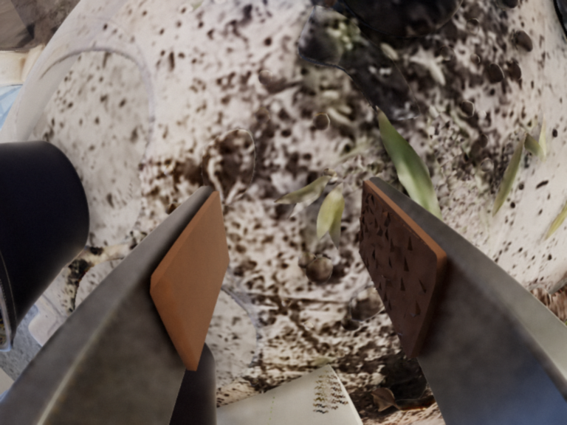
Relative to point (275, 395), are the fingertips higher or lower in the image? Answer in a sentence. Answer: In the image, the fingertips appear higher than point (275, 395).
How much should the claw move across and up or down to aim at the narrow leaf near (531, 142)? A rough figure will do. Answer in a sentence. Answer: Relative to where the gripper currently aims, the narrow leaf near (531, 142) lies 5 inches right and 1 inch up.
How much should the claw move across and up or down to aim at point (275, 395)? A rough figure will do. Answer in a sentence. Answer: Relative to where the gripper currently aims, point (275, 395) lies 0 inches left and 6 inches down.
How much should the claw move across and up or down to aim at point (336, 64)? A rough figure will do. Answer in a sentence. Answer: Relative to where the gripper currently aims, point (336, 64) lies 1 inch right and 2 inches up.
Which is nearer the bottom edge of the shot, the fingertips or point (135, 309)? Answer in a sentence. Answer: Point (135, 309) is nearer the bottom of the shot than the fingertips.
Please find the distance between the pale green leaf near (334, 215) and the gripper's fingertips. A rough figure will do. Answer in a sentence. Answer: The distance separating the pale green leaf near (334, 215) from the fingertips is 2 inches.
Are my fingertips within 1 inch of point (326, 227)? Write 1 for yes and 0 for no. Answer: 0
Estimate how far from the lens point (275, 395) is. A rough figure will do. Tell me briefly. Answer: In camera coordinates, point (275, 395) has a depth of 7 inches.
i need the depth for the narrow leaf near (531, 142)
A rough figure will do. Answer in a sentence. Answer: Measured from the camera, the narrow leaf near (531, 142) is 4 inches away.
